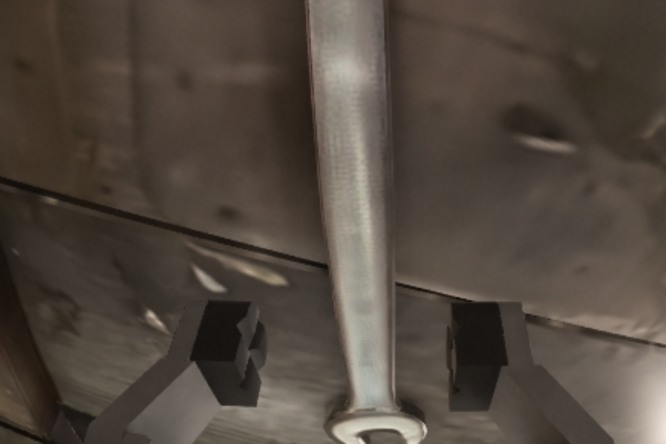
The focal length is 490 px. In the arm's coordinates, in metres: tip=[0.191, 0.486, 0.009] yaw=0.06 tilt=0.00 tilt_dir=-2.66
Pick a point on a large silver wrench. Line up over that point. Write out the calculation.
Large silver wrench: at (352, 202)
Where the gripper would land: (359, 255)
Offset right in the picture ≈ -0.001 m
Offset up in the picture ≈ 0.017 m
Picture right, in the arm's axes = (cos(yaw), sin(yaw)) = (cos(0.06), sin(0.06)) = (0.998, 0.060)
Picture up, in the arm's axes = (-sin(yaw), cos(yaw)) = (-0.060, 0.998)
Move = offset right × picture right + offset up × picture up = -0.001 × (0.998, 0.060) + 0.017 × (-0.060, 0.998) = (-0.002, 0.017) m
Target = tip + move = (0.191, 0.486) + (-0.002, 0.017) = (0.189, 0.503) m
Distance to move = √((-0.002)² + 0.017²) = 0.017 m
Lined up before moving (within 0.02 m)? 0.017 < 0.02, so yes
